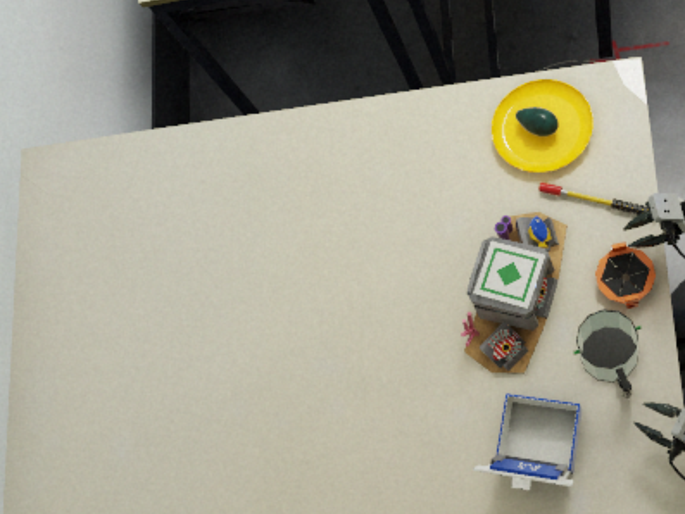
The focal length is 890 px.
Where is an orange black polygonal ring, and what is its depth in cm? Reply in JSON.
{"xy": [644, 283], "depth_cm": 163.1}
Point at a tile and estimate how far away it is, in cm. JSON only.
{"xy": [513, 282], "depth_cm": 159.6}
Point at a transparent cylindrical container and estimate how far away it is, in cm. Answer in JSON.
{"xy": [599, 340], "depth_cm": 164.0}
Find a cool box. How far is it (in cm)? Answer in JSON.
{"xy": [549, 426], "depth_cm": 161.7}
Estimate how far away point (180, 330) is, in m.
1.829
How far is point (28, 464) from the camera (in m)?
1.818
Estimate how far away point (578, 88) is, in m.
1.790
